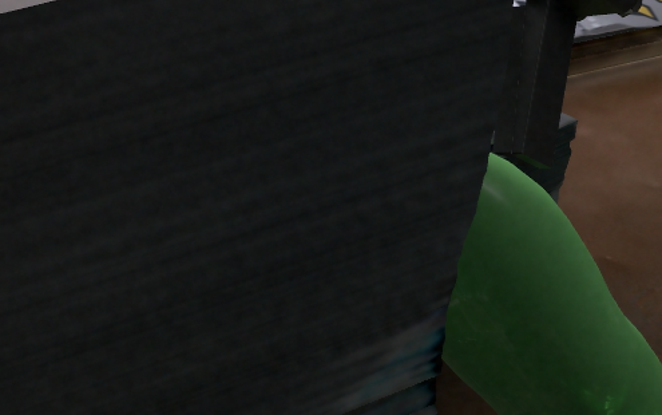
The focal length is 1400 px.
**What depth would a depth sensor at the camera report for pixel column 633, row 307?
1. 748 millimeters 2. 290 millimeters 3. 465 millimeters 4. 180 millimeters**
1

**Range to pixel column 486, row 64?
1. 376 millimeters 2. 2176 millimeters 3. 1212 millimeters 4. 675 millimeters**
1

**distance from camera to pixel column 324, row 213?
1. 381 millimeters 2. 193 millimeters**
1

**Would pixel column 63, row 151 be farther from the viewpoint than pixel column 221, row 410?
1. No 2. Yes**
1

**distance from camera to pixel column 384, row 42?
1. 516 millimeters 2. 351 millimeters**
2

